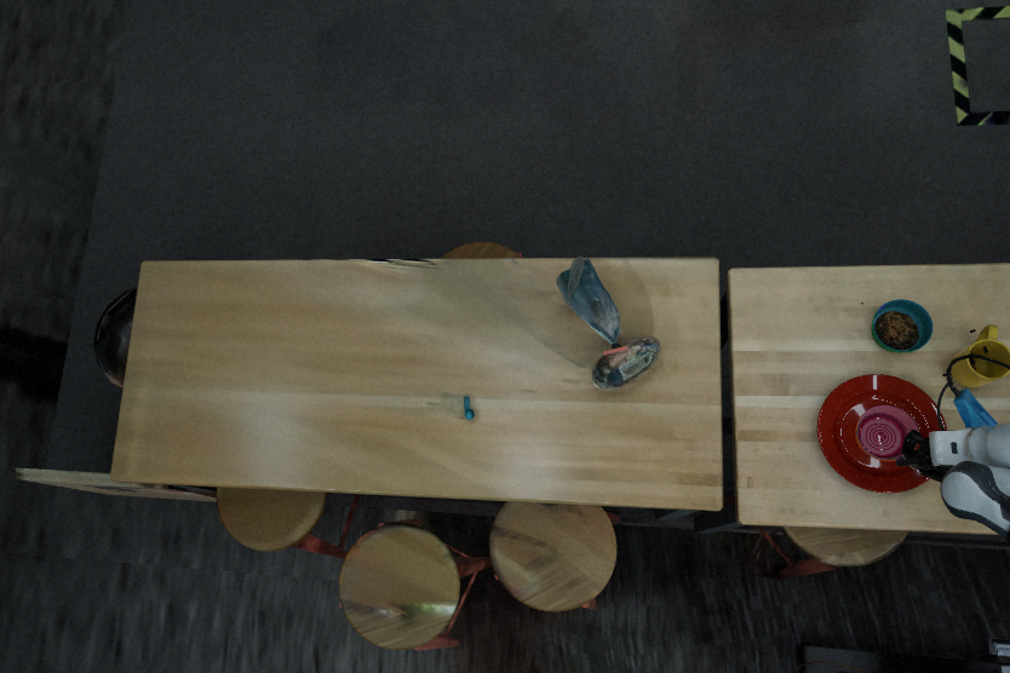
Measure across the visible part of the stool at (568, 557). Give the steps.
Physical size ≈ 32.8 cm
Edge pixels: (489, 554), (615, 560)
Size in pixels = sqrt((615 - 489)^2 + (560 - 554)^2) = 126 px
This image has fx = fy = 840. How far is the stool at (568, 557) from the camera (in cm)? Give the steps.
Depth = focal length * physical size / size in pixels = 840 * 32.8 / 126 = 218.7 cm
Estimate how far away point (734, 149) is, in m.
3.06
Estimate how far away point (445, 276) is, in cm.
211.0
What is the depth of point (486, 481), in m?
1.97
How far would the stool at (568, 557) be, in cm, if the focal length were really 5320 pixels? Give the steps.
Depth = focal length * physical size / size in pixels = 5320 * 32.8 / 126 = 1384.9 cm
